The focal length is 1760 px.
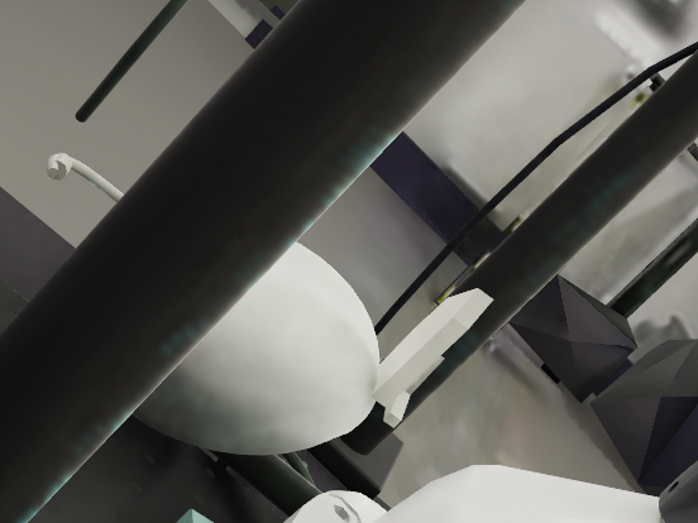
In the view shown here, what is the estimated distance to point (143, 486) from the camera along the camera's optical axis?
2.166ft

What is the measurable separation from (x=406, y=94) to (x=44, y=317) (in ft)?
0.250

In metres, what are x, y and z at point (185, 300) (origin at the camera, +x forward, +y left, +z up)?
(0.303, 0.028, -0.007)

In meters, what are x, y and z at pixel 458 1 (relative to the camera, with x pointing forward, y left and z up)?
(0.283, -0.017, 0.041)

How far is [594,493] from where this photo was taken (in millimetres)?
597

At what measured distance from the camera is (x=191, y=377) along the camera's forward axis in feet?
2.008

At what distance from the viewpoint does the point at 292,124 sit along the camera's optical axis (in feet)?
0.954

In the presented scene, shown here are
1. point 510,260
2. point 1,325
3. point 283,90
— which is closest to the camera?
point 283,90

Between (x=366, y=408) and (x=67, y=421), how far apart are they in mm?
336

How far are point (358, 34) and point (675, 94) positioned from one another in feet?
1.662

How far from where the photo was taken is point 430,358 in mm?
634

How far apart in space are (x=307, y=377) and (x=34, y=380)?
0.304 meters

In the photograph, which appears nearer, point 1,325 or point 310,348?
point 310,348

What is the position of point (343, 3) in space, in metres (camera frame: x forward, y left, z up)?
(0.287, 0.001, 0.042)

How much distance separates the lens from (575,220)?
78.9 cm

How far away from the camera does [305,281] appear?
0.656 metres

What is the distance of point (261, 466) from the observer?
706 mm

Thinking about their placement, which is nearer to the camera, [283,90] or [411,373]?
[283,90]

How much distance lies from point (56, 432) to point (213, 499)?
385 millimetres

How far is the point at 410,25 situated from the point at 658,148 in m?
0.508

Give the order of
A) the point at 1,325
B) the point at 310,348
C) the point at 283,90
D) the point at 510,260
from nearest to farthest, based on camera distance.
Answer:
the point at 283,90 → the point at 310,348 → the point at 1,325 → the point at 510,260

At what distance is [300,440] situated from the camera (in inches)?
25.16
